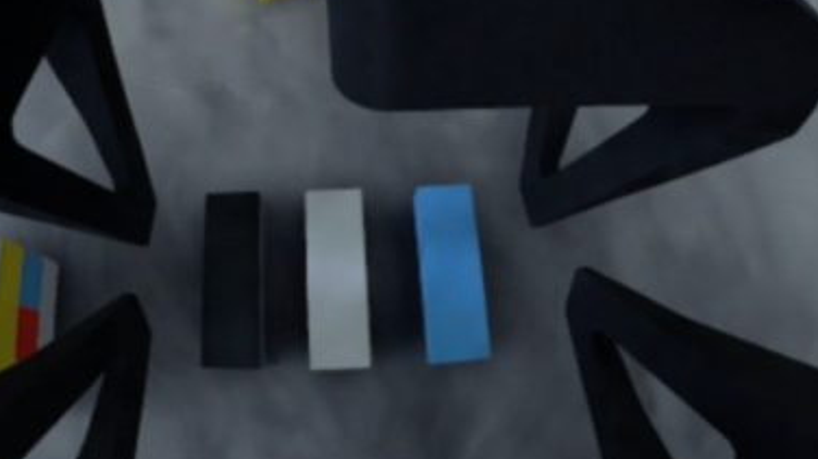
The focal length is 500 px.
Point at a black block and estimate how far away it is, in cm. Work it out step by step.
Pixel: (233, 236)
Endpoints: (202, 280), (263, 280)
Span in the image = 263 - 202 = 61 px
True span ~ 1.7 cm
Distance = focal length * true span / span in the image = 500 * 1.7 / 61 = 13.9 cm
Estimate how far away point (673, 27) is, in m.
0.043
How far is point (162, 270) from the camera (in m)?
0.146
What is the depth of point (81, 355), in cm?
7.8
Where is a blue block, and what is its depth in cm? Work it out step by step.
Pixel: (451, 214)
Endpoints: (420, 276), (480, 270)
Span in the image = sqrt((480 - 420)**2 + (276 - 270)**2) = 60 px
True span ~ 1.7 cm
Distance = focal length * true span / span in the image = 500 * 1.7 / 60 = 14.2 cm
